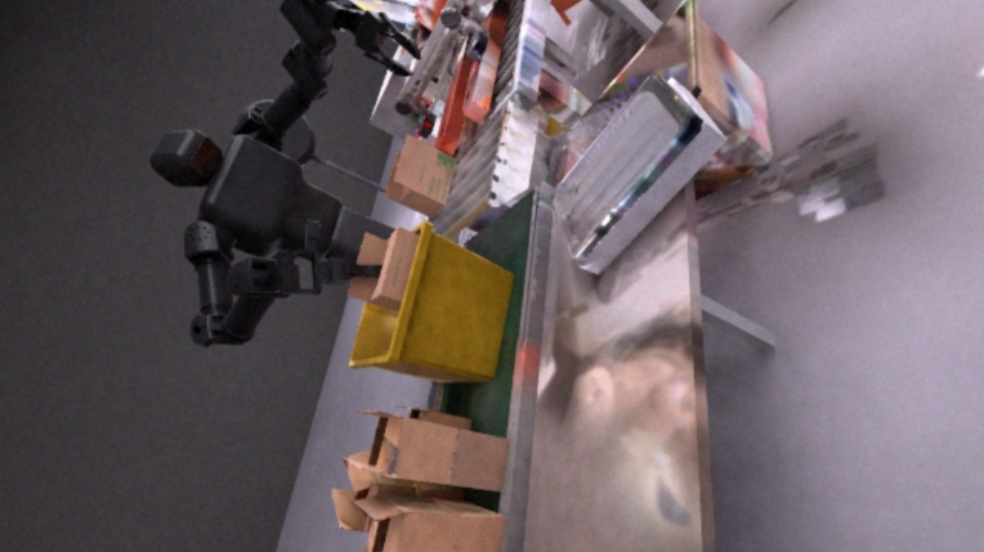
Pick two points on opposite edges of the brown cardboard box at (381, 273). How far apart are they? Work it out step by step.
Actual size ≈ 19.1 cm
Edges: (373, 303), (394, 230)
Apparent size = √((394 - 373)² + (303 - 230)²) = 76 px
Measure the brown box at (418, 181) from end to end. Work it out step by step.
Actual size ≈ 20.8 cm
Edges: (406, 206), (435, 148)
Apparent size = √((435 - 406)² + (206 - 148)²) = 65 px
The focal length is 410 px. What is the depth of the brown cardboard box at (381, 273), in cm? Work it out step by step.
Depth = focal length · actual size / apparent size = 410 · 19.1 / 76 = 103.0 cm
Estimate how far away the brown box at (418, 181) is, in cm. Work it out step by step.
Depth = focal length · actual size / apparent size = 410 · 20.8 / 65 = 131.2 cm
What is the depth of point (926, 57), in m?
0.80
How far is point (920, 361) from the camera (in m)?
0.68
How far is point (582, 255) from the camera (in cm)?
84.6
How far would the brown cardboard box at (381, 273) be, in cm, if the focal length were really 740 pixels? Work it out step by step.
Depth = focal length · actual size / apparent size = 740 · 19.1 / 76 = 186.0 cm
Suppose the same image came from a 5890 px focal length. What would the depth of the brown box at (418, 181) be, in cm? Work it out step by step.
Depth = focal length · actual size / apparent size = 5890 · 20.8 / 65 = 1884.8 cm
